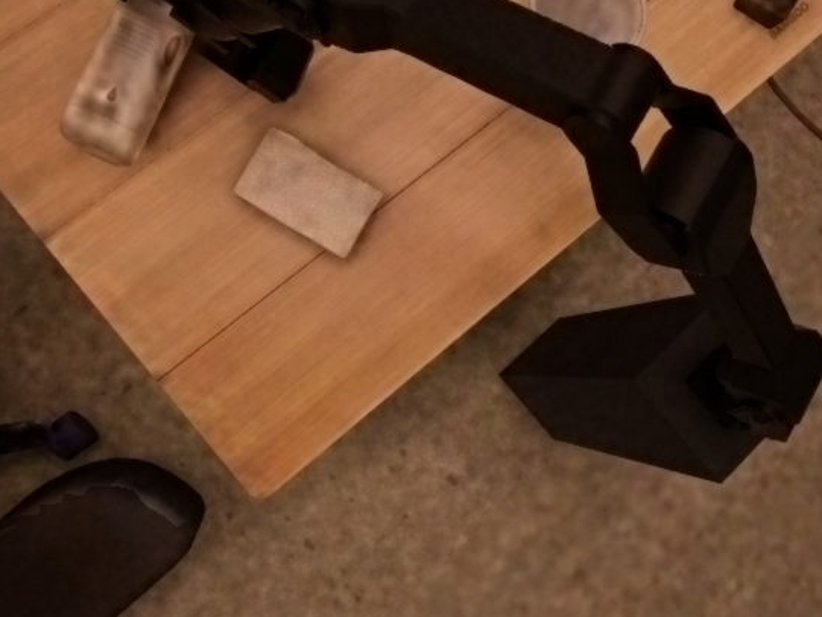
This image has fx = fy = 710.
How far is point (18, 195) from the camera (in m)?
0.604
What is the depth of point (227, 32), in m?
0.512
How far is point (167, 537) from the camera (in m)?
0.850
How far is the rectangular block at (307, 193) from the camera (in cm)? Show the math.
Real size ≈ 11.4 cm
Opposite edges: (250, 159), (362, 226)
Apparent size = sqrt((362 - 250)^2 + (226 - 159)^2) = 131 px
Depth = focal length * real size / apparent size = 710 * 11.4 / 131 = 61.8 cm
